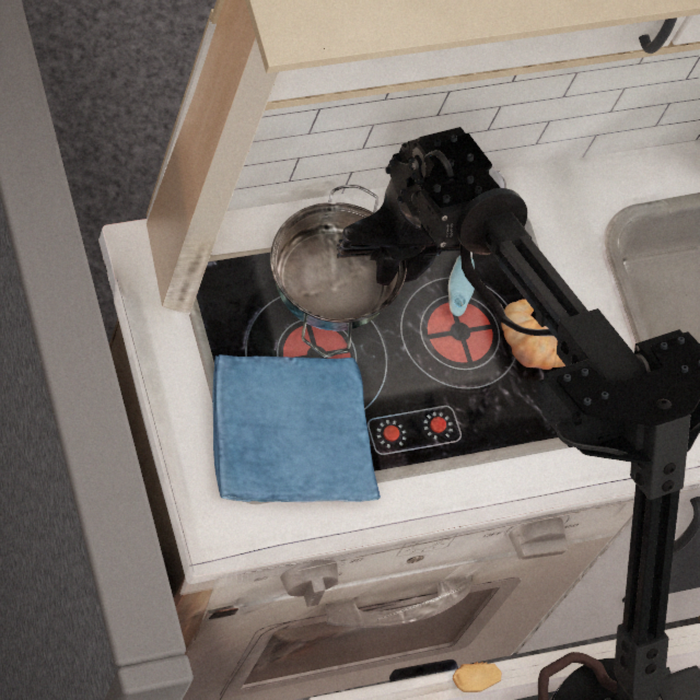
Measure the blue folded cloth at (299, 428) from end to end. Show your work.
Actual span ≈ 11.3 cm
Edges: (213, 428), (367, 428)
Span in pixels = 367 - 213 = 154 px
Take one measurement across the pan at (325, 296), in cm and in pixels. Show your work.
Actual span ≈ 10.0 cm
Edges: (308, 206), (368, 322)
Span in pixels = √((368 - 308)² + (322 - 206)²) = 131 px
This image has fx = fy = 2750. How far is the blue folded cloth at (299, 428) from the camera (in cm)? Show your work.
Distance = focal length · actual span / span in pixels = 2750 · 11.3 / 154 = 201.8 cm
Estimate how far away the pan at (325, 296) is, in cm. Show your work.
Distance = focal length · actual span / span in pixels = 2750 · 10.0 / 131 = 209.9 cm
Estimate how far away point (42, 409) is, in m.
1.734
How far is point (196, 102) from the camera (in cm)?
187.0
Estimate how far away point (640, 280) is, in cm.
219.7
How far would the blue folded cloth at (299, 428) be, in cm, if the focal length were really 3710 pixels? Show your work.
Distance = focal length · actual span / span in pixels = 3710 · 11.3 / 154 = 272.2 cm
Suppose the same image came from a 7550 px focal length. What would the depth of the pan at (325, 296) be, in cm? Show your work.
Distance = focal length · actual span / span in pixels = 7550 · 10.0 / 131 = 576.3 cm
